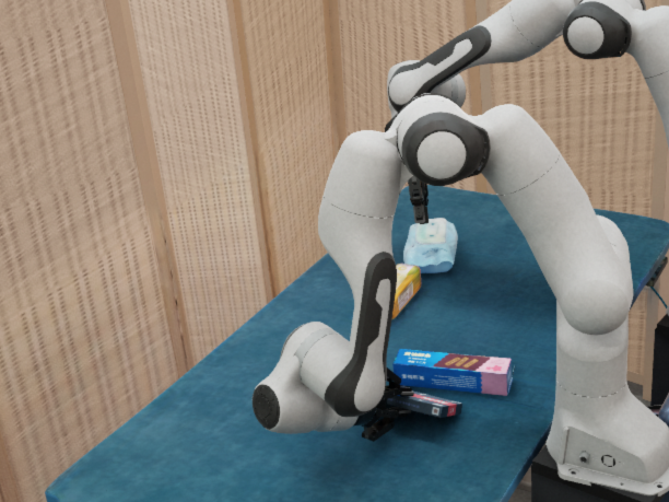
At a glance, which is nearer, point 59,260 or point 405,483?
point 405,483

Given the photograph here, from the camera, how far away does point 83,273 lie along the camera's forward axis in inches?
96.25

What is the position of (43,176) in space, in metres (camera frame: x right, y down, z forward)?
(-0.634, -0.162, 2.308)

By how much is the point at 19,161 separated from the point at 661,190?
1640 millimetres

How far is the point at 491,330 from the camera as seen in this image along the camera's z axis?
2.155 m

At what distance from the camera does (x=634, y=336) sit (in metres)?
3.067

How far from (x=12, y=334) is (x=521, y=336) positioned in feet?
3.717

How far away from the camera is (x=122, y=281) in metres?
2.513

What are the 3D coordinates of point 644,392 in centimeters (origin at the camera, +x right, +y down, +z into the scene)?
(91.3, 41.5, 312.3)

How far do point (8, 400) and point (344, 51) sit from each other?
1.474m

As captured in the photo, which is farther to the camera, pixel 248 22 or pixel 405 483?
pixel 248 22

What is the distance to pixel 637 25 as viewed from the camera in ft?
6.201

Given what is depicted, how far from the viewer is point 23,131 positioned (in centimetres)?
224.9

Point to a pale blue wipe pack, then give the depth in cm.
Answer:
(432, 257), 236.3 cm

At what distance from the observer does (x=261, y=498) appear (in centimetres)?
175.4

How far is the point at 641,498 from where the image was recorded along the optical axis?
1.641 metres

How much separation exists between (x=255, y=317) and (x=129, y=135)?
0.512 meters

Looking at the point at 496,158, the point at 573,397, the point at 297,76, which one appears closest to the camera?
the point at 496,158
